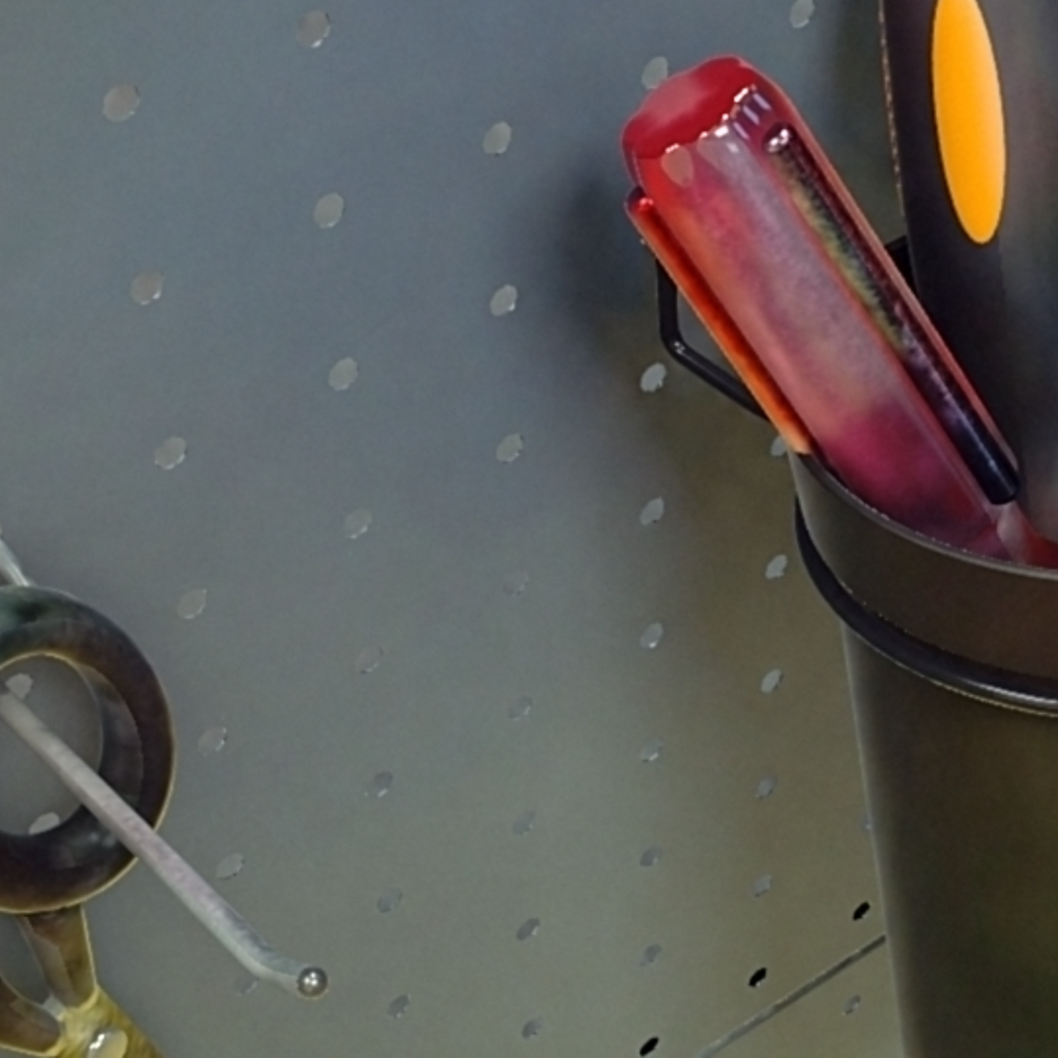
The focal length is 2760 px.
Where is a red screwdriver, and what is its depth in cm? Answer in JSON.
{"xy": [742, 220], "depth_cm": 30.6}
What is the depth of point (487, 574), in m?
0.386
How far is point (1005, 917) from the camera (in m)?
0.354
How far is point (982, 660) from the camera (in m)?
0.322
